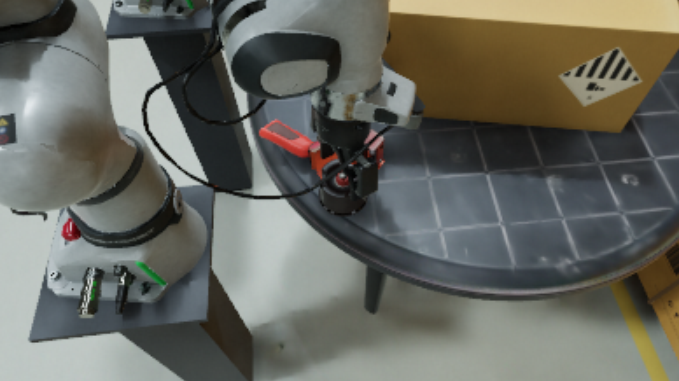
the camera and the spot at pixel column 490, row 46 more than 2000 mm apart?
No.
What's the range from the camera to the brown cardboard box at column 606, row 4?
Somewhere near 714 mm.
Find the depth of the spot at pixel column 198, row 343.
Roughly 950 mm.
How far is the spot at pixel column 595, row 49 from me, looking through this camera?
Maybe 722 mm.
Please compute the straight-line distance between the brown cardboard box at column 606, row 4 and the spot at pixel column 198, row 343.
It's about 908 mm.
How far away from the viewer does the spot at pixel column 413, row 140 sit?
I'd estimate 877 mm.
